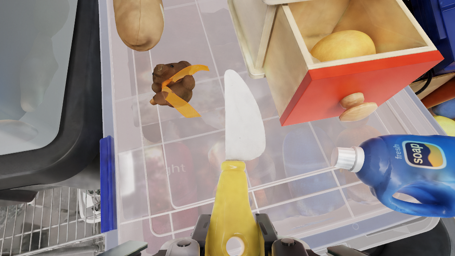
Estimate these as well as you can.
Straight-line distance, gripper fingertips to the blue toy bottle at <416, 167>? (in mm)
175 millimeters
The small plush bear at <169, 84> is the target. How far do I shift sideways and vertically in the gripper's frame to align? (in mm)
left 68 millimeters / up 114 millimeters
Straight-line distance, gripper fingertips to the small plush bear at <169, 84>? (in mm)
178 millimeters
